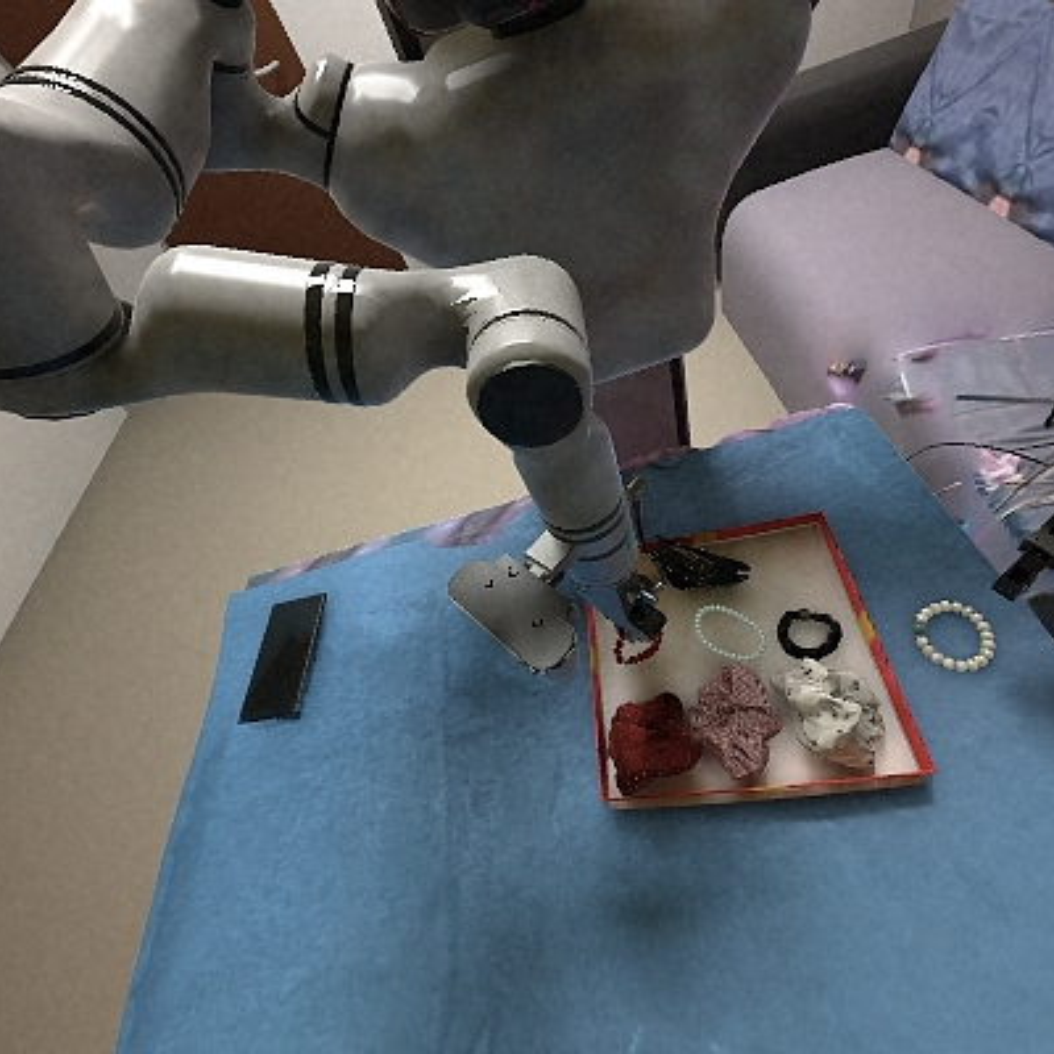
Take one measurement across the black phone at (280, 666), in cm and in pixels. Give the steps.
Physical span ≈ 15.6 cm
Edge pixels: (267, 719), (298, 598)
Span in the image = √((298 - 267)² + (719 - 598)²) = 125 px
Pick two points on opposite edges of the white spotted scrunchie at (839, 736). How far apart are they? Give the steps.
Physical span ≈ 7.7 cm
Edge pixels: (796, 732), (874, 695)
Span in the image = √((874 - 796)² + (732 - 695)²) = 86 px
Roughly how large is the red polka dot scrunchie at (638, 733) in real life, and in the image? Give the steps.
Physical span ≈ 7.0 cm
Edge pixels: (611, 756), (684, 727)
Span in the image = √((684 - 611)² + (756 - 727)²) = 79 px
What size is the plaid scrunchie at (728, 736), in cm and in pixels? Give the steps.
Physical span ≈ 7.6 cm
Edge pixels: (708, 750), (768, 695)
Span in the image = √((768 - 708)² + (750 - 695)²) = 81 px
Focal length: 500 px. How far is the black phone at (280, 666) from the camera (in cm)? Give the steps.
Distance from the camera = focal length · physical span / span in the image = 500 · 15.6 / 125 = 62.4 cm
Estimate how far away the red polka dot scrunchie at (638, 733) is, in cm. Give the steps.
Distance from the camera = focal length · physical span / span in the image = 500 · 7.0 / 79 = 44.3 cm
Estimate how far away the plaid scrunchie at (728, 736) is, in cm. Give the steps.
Distance from the camera = focal length · physical span / span in the image = 500 · 7.6 / 81 = 46.9 cm
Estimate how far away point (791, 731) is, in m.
0.463
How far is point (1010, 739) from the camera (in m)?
0.423
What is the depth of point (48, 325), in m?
0.188
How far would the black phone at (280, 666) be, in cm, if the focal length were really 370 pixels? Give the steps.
Distance from the camera = focal length · physical span / span in the image = 370 · 15.6 / 125 = 46.2 cm
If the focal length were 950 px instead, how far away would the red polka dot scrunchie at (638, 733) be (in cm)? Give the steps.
Distance from the camera = focal length · physical span / span in the image = 950 · 7.0 / 79 = 84.2 cm
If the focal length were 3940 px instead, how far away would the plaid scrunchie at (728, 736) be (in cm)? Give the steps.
Distance from the camera = focal length · physical span / span in the image = 3940 · 7.6 / 81 = 369.7 cm
